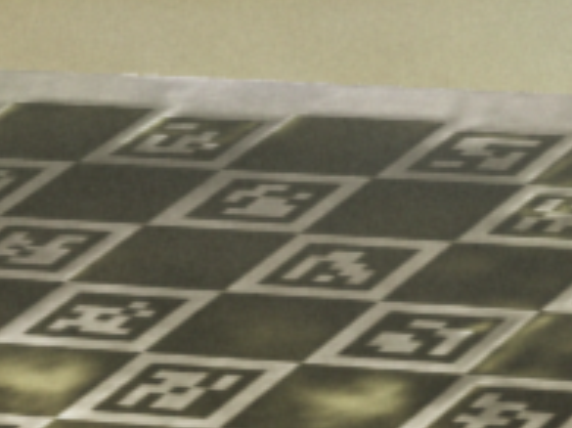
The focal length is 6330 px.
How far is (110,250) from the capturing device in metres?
0.742

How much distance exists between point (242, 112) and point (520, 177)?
0.163 feet

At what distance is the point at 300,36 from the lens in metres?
1.029

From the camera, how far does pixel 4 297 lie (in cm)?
73.0

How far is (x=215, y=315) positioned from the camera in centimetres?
71.6

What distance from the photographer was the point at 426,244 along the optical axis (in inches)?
28.78

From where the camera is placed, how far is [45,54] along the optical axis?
1.041 m

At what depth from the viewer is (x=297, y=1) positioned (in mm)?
1028

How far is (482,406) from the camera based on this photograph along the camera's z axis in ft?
2.227

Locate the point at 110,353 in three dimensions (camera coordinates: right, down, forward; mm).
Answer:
(-20, 16, 708)

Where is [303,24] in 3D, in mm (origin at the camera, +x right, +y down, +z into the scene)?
(3, -31, 1028)

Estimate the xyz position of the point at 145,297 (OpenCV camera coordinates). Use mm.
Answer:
(-16, 10, 724)

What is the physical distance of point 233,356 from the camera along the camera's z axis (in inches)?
27.65
